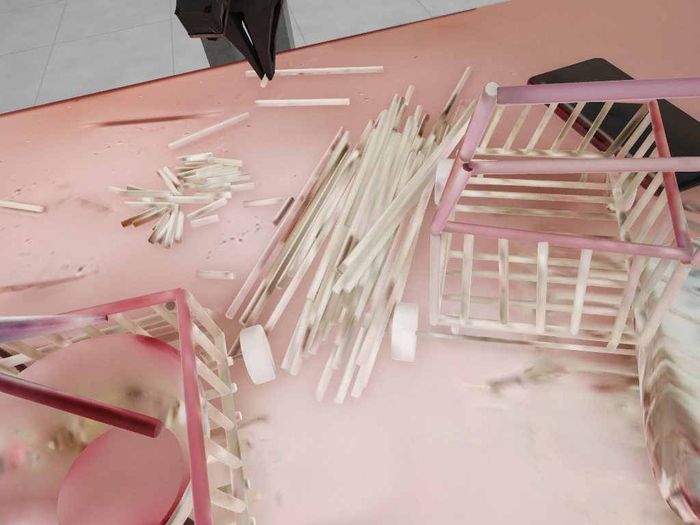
The z-distance from the camera to the pink frame stick cart @ <264, 372> is 24.0 centimetres.
Looking through the camera, point <354, 266> is about 28.2 centimetres away.
Taking point <675, 409> as the reference, point <463, 210> is farther away by 10.0 centimetres.
Of point <681, 115> and point <301, 363>, the more distant from the viewpoint is point <681, 115>.
As for point <683, 117> and point <441, 284>, the farther away is point <683, 117>.
